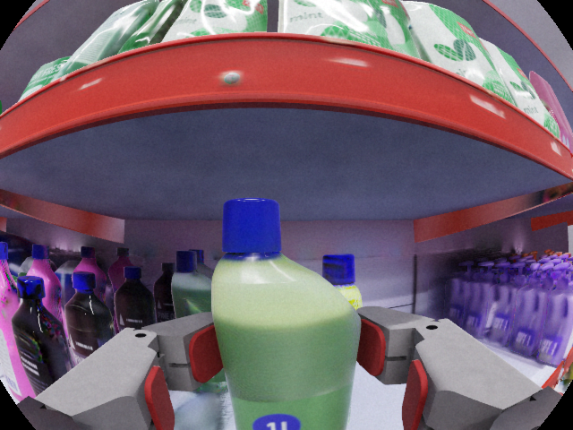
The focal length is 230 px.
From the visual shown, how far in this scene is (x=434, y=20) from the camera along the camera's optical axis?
0.473 feet

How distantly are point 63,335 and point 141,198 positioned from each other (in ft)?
0.697

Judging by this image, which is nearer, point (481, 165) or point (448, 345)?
point (448, 345)

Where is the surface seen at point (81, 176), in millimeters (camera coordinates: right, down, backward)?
(-207, -39, -161)

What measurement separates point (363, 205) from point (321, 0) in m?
0.303

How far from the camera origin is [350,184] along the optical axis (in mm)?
231

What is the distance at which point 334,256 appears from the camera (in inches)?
7.66

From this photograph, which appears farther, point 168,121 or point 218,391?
point 218,391

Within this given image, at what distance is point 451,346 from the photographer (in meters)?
0.059

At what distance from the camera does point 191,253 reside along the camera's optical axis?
0.292 meters

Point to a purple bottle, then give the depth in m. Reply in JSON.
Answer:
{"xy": [499, 322], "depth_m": 0.276}

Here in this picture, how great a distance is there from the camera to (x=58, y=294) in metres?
0.190

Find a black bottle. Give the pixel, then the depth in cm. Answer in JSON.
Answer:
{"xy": [59, 332], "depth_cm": 10.9}

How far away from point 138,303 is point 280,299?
1.000ft

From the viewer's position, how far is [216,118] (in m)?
0.104

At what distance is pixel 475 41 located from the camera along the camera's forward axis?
0.446 feet

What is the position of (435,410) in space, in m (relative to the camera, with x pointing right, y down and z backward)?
(0.043, 0.057, -0.038)

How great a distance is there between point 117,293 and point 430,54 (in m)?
0.510

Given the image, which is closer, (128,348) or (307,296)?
(128,348)
